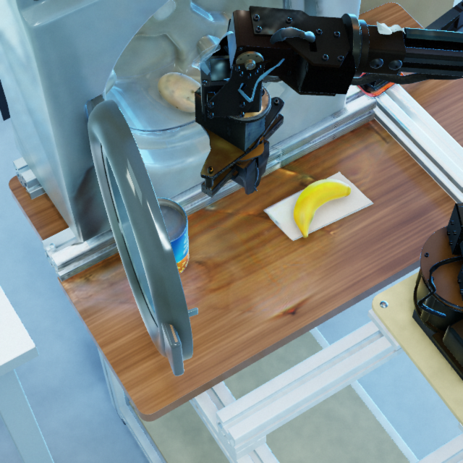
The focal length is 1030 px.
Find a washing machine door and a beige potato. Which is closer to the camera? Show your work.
Washing machine door: pixel (145, 231), depth ≈ 85.7 cm
Beige potato: pixel (173, 83), depth ≈ 119.2 cm
Compare the depths: 85.7 < 119.2
Closer: washing machine door
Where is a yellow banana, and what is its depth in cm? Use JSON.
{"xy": [306, 203], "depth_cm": 122.5}
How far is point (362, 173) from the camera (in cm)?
128.8
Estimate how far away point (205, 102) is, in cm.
77.3
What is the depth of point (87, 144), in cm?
105.8
